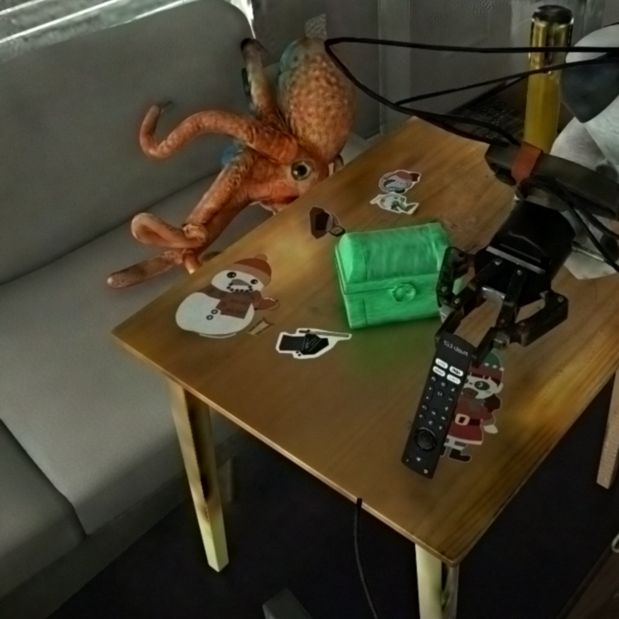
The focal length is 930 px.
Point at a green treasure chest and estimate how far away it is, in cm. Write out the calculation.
Location: (380, 293)
Opposite edges: (389, 228), (403, 321)
Span in pixels = √((403 − 389)² + (321 − 228)²) = 94 px
Real span ≈ 11.4 cm
Distance from the camera = focal length × real span / span in pixels = 930 × 11.4 / 94 = 112.8 cm
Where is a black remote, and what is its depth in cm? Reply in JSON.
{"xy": [456, 349], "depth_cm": 86.3}
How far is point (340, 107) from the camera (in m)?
1.98
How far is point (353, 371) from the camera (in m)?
1.05
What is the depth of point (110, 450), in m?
1.61
